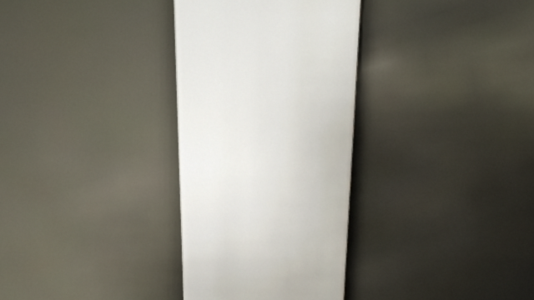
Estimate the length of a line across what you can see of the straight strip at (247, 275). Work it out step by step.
True size ≈ 1.4 cm
Opposite edges: (182, 275), (345, 275)
Apparent size = 345 − 182 = 163 px
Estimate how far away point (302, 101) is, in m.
0.074
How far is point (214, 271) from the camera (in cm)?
8.2
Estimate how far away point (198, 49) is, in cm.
7.3
